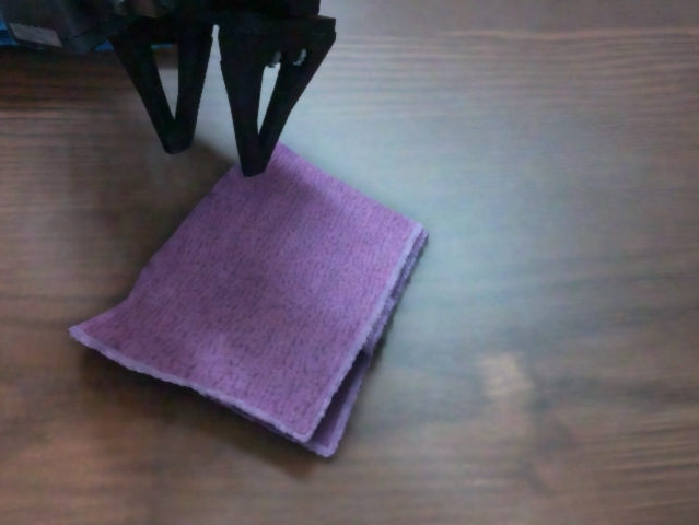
Question: How much distance separates the camera from the purple cloth at (290, 314)?
Answer: Around 29.3 centimetres

Question: For this image, is the point at (131, 260) less than 15 centimetres away from the camera?
Answer: No

Question: Need the closer of the point at (384, 2) and the point at (365, 412) to the camera.
Answer: The point at (365, 412)

Question: Estimate the camera's range to the point at (338, 452).
Answer: Around 28.0 centimetres

Question: Estimate the real-world distance between the purple cloth at (290, 314) and the point at (365, 412).
Answer: Around 5.9 centimetres

Question: Depth-wise, the point at (561, 26) or the point at (184, 33): which comes first?
Answer: The point at (184, 33)

Question: Tell me if the point at (649, 131) is beyond 20 centimetres from the camera.
Answer: Yes

